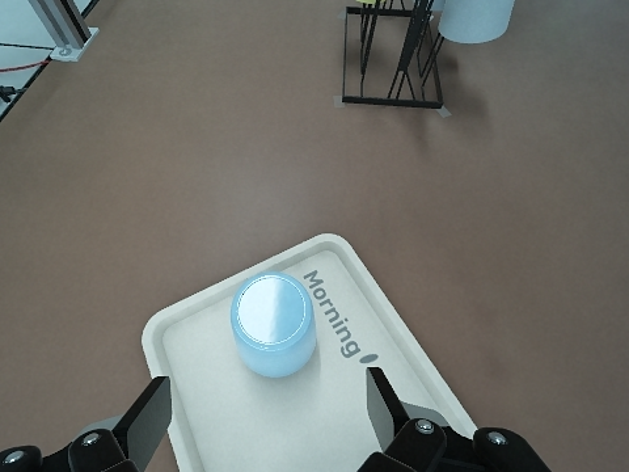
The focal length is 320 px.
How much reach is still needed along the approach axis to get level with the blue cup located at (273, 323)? 6.2 centimeters in the pointing direction.
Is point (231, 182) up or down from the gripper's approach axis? The gripper should go up.
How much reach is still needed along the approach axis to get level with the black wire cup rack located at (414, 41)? 23.4 centimeters in the pointing direction.
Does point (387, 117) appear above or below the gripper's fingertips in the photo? In the photo, point (387, 117) is above the gripper's fingertips.
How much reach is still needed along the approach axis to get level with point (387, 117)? 29.4 centimeters in the pointing direction.
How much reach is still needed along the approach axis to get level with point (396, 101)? 29.9 centimeters in the pointing direction.
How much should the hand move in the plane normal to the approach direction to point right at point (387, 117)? Move 14.1 centimeters right and 20.4 centimeters up.
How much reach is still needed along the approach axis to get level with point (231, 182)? 23.5 centimeters in the pointing direction.
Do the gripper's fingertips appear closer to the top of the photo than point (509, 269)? No.
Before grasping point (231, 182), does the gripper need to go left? yes
